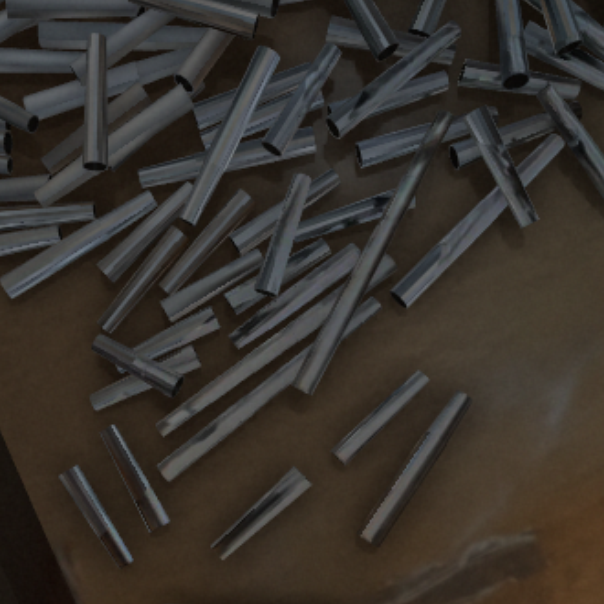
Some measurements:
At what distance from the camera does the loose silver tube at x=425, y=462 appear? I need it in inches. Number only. 10.0
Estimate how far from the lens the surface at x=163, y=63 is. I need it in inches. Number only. 10.7
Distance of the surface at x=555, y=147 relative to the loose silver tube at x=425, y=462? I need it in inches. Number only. 4.3
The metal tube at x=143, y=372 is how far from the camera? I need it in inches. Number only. 9.8
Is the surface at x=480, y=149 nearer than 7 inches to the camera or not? no
